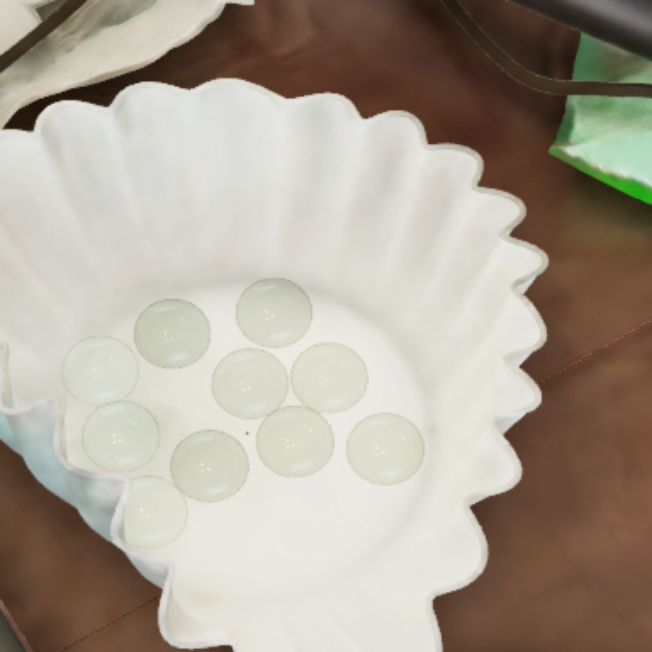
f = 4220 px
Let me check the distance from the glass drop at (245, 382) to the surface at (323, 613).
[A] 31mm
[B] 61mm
B
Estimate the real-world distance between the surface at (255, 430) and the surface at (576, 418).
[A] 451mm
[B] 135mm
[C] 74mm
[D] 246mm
C
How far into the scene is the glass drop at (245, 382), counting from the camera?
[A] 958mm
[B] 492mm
A
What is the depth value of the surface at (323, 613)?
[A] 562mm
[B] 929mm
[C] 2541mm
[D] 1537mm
B
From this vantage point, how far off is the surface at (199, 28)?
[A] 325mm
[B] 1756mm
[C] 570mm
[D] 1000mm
D
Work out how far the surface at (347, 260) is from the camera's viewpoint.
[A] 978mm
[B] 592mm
A
